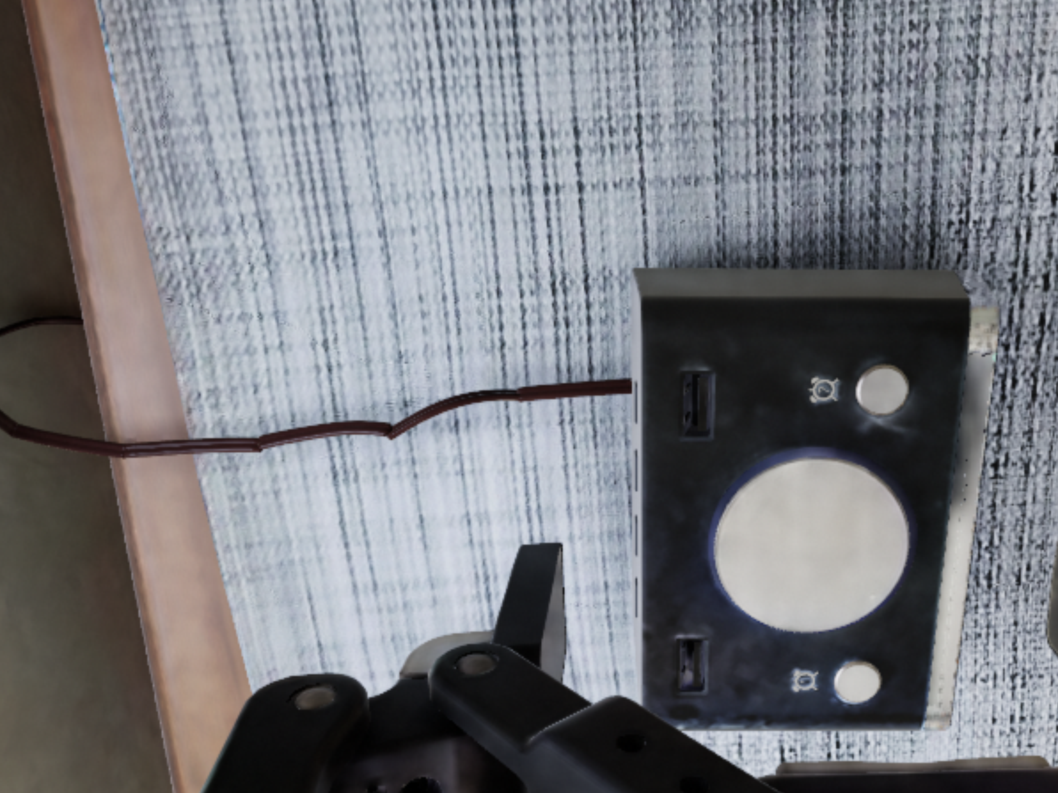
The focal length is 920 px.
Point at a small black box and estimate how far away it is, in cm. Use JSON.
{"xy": [753, 391], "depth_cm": 17.9}
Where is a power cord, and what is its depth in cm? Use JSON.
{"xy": [139, 451], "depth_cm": 24.8}
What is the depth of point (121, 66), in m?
0.220
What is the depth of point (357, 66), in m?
0.220
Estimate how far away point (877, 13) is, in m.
0.219
